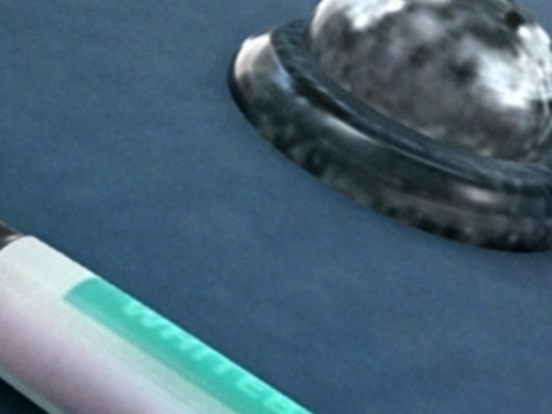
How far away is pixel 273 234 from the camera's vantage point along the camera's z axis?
0.227 metres

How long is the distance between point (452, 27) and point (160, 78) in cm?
6.0

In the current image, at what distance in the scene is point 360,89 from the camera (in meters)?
0.259

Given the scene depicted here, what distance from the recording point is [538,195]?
0.263 meters

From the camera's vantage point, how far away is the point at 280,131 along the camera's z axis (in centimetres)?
25.8

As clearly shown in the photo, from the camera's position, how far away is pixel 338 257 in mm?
229

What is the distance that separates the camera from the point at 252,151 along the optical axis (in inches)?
9.97

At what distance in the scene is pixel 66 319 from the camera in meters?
0.153

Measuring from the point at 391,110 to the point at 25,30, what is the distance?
75mm

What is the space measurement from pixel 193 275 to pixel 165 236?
11mm

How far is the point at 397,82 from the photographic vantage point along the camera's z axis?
0.255 m

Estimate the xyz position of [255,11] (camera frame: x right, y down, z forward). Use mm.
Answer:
(-5, -49, 327)

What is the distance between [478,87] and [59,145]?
0.276 feet

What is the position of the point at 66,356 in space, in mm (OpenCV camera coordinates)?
(-25, 18, 151)
